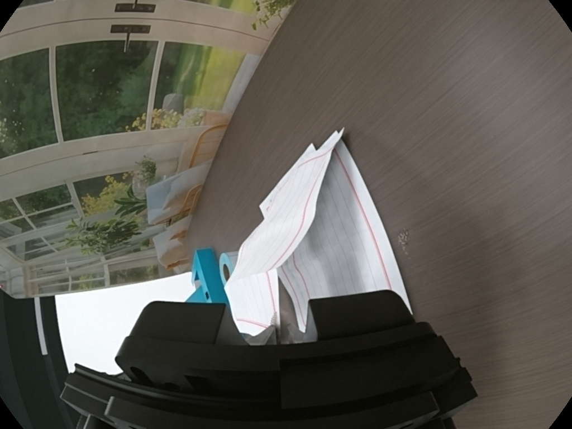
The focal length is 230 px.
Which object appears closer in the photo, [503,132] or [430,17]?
[503,132]

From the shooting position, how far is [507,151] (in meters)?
0.124

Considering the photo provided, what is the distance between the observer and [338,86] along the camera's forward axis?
0.270 m

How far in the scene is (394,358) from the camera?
0.030 m

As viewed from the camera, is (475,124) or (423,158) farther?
(423,158)

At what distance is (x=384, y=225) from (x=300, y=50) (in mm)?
309

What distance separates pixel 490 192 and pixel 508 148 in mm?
42

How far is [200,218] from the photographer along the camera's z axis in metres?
0.853

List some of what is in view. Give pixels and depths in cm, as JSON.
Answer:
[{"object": "white document sheet", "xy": [248, 314], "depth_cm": 22.1}]

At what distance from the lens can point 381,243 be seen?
9.35 inches

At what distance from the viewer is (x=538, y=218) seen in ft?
0.345

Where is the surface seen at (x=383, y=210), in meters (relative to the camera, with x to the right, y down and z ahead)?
(0.105, -0.005, 0.237)

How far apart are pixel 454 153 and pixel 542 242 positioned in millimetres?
111

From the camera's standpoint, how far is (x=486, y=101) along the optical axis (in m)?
0.131

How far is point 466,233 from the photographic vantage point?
0.162m

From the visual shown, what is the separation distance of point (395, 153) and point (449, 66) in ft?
0.363

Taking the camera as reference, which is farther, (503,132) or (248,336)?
(248,336)

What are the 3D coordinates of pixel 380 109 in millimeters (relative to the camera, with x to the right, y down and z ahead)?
(104, -116, 225)
